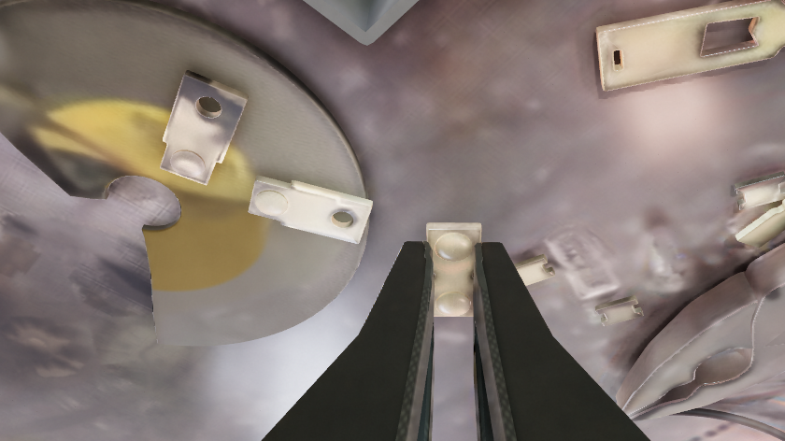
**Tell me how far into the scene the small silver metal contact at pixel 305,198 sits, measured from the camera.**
Relative to the camera, the small silver metal contact at pixel 305,198 sits at a depth of 0.162 m.

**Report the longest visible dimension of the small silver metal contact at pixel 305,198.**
Taking its longest dimension, the small silver metal contact at pixel 305,198 measures about 0.025 m.

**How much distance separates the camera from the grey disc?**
By my estimate, the grey disc is 0.182 m from the camera.

